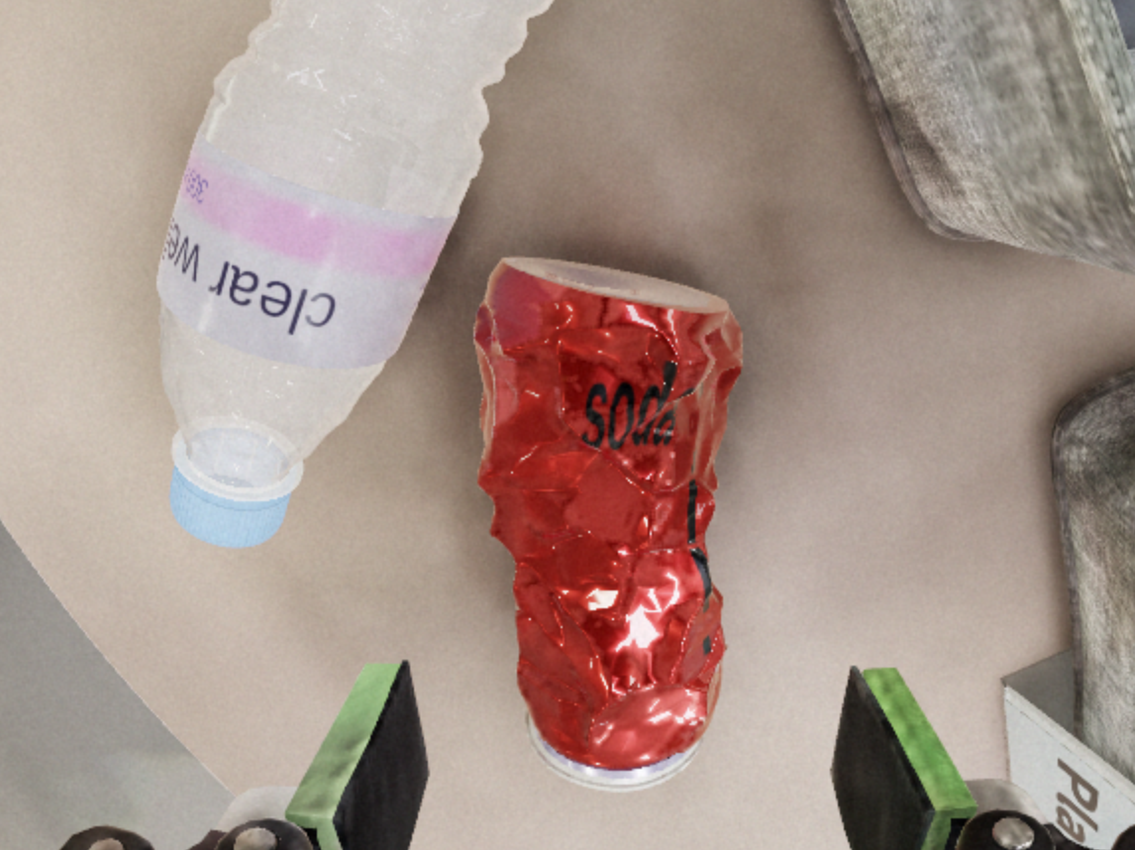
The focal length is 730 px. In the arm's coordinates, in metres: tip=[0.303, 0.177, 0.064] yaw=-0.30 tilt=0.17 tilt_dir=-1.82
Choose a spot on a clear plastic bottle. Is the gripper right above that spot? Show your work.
Clear plastic bottle: at (264, 349)
Where the gripper would land: (628, 577)
Gap right in the picture ~ -0.066 m
Gap up in the picture ~ 0.055 m
Picture right, in the arm's axes = (cos(yaw), sin(yaw)) = (cos(-0.30), sin(-0.30)) = (0.955, -0.296)
Picture up, in the arm's axes = (-sin(yaw), cos(yaw)) = (0.296, 0.955)
Move = gap right * picture right + gap up * picture up = -0.066 * (0.955, -0.296) + 0.055 * (0.296, 0.955) = (-0.047, 0.072) m
New position = tip + move = (0.303, 0.177) + (-0.047, 0.072) = (0.256, 0.249) m
Distance to move = sqrt((-0.047)**2 + 0.072**2) = 0.086 m
Lined up (within 0.02 m)? 0.086 >= 0.02, so no
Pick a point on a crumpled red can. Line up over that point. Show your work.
Crumpled red can: at (569, 409)
Where the gripper would land: (628, 577)
Gap right in the picture ~ -0.011 m
Gap up in the picture ~ 0.040 m
Picture right, in the arm's axes = (cos(yaw), sin(yaw)) = (cos(-0.30), sin(-0.30)) = (0.955, -0.296)
Picture up, in the arm's axes = (-sin(yaw), cos(yaw)) = (0.296, 0.955)
Move = gap right * picture right + gap up * picture up = -0.011 * (0.955, -0.296) + 0.040 * (0.296, 0.955) = (0.001, 0.041) m
New position = tip + move = (0.303, 0.177) + (0.001, 0.041) = (0.304, 0.218) m
Distance to move = sqrt(0.001**2 + 0.041**2) = 0.041 m
Lined up before moving (within 0.02 m)? 0.041 >= 0.02, so no
